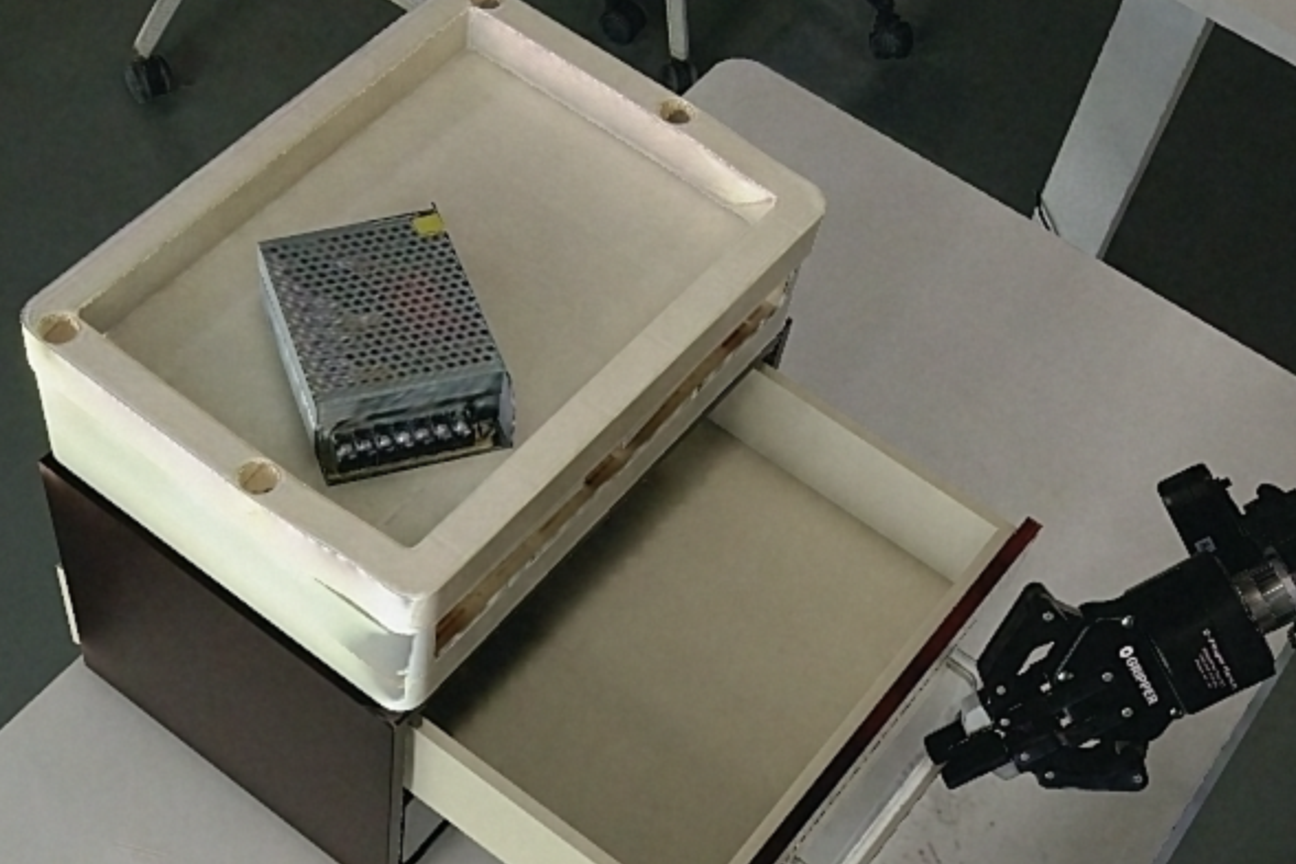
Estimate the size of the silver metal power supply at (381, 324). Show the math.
Real size: about 12.9 cm
Edge pixels: (359, 222), (414, 468)
Apparent size = sqrt((414 - 359)^2 + (468 - 222)^2) = 252 px
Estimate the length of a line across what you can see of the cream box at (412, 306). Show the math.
Real size: about 36.2 cm
Edge pixels: (177, 551), (638, 72)
Apparent size = sqrt((638 - 177)^2 + (551 - 72)^2) = 665 px
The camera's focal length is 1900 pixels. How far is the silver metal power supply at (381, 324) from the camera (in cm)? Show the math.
Depth = focal length * real size / apparent size = 1900 * 12.9 / 252 = 97.3 cm
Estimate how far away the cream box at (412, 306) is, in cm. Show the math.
Depth = focal length * real size / apparent size = 1900 * 36.2 / 665 = 103.4 cm
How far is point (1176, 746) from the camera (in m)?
1.226
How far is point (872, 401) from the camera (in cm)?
134.5
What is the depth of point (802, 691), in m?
1.064
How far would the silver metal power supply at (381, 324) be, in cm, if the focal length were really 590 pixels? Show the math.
Depth = focal length * real size / apparent size = 590 * 12.9 / 252 = 30.2 cm
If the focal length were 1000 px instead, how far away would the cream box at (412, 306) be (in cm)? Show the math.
Depth = focal length * real size / apparent size = 1000 * 36.2 / 665 = 54.4 cm
